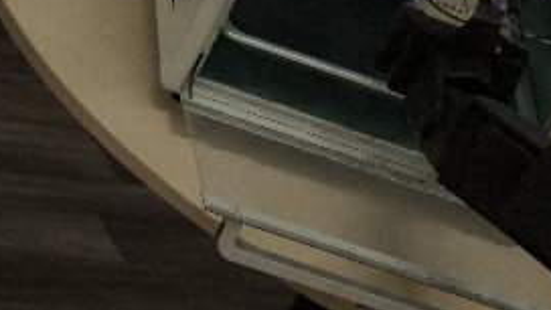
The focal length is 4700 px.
<question>How far does the surface at [80, 246] sit from the surface at [86, 207]? Measure in feet.</question>
<answer>0.3</answer>
<question>What's the distance to the surface at [45, 274] from the camera position? Measure in feet.</question>
<answer>17.1</answer>
<question>Kindly provide the distance between the surface at [235, 248] and the surface at [181, 274]. Measure in feet.</question>
<answer>4.8</answer>
<question>So how much further back is the surface at [80, 246] than the surface at [235, 248], then? Measure in feet.</question>
<answer>4.6</answer>
<question>How far away does the surface at [86, 207] sit from the point where this was shot? Measure in feet.</question>
<answer>17.6</answer>
<question>Depth estimate for the surface at [181, 274], please. Measure in feet.</question>
<answer>17.5</answer>
